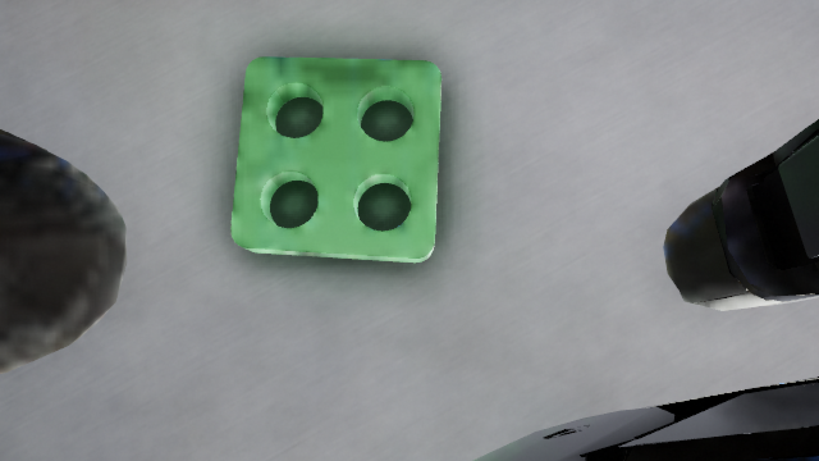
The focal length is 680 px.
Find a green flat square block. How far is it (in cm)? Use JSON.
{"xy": [342, 96], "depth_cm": 14.6}
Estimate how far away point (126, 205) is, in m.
0.154
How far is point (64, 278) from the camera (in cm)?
8.0
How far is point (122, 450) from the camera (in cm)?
14.7
